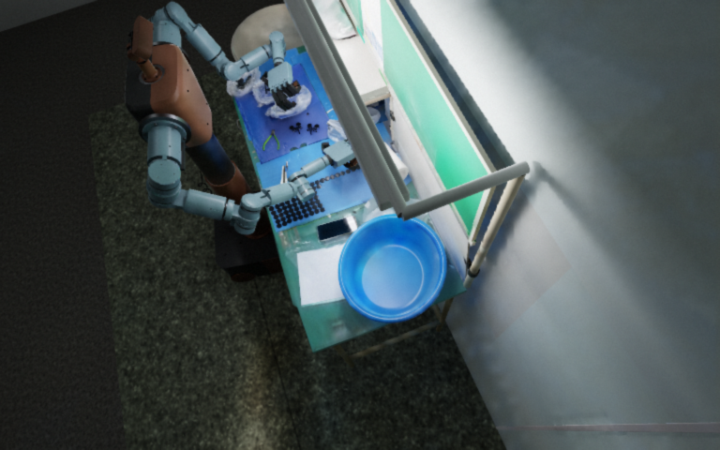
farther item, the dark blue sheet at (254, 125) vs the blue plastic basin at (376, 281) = dark blue sheet
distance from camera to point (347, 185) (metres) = 1.8
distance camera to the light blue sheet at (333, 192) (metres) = 1.8
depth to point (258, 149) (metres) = 2.0
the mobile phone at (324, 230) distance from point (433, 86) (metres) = 0.8
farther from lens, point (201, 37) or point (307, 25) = point (201, 37)
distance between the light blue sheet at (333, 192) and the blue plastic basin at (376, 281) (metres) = 0.4
